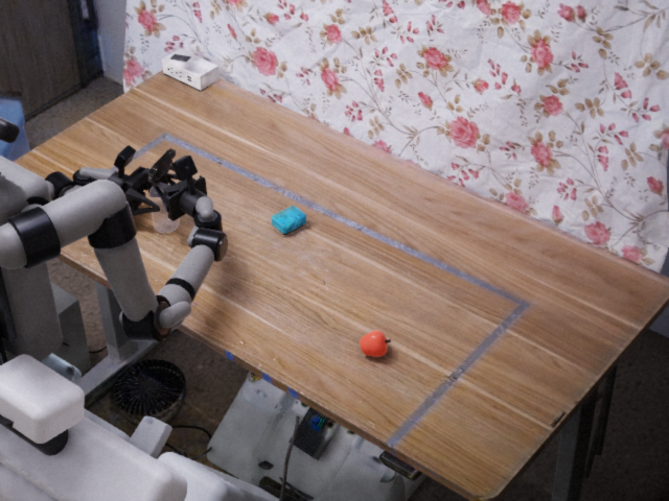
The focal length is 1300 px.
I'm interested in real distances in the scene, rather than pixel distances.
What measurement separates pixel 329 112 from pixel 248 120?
21.0 centimetres

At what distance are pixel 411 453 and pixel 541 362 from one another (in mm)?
358

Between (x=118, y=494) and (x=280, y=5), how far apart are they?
130.9cm

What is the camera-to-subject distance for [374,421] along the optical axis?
2.492 metres

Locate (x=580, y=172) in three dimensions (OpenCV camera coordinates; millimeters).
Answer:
(534, -169, 2816)

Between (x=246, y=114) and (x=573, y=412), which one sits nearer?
(x=573, y=412)

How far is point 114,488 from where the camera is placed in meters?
2.404

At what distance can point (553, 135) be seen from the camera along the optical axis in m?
2.812

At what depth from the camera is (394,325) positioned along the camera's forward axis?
8.834 ft

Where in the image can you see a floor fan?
(153, 396)

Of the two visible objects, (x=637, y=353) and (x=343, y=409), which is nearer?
(x=343, y=409)

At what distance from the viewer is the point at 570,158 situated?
2.814 metres

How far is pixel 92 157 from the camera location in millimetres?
3158

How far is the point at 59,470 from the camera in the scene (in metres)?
2.459

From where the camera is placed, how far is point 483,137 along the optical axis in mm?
2931

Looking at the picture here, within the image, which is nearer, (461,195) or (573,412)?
(573,412)

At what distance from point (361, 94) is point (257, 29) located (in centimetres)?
32.7

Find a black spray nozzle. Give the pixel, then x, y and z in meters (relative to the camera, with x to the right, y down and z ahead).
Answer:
(162, 168), at (-0.375, -0.179, 2.837)

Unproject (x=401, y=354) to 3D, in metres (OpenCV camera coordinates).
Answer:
(0.136, 0.210, 2.628)

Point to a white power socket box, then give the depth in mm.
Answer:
[172,64], 3382 mm

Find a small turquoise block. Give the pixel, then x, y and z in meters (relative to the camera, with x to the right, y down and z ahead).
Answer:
(284, 219), at (-0.111, -0.069, 2.910)
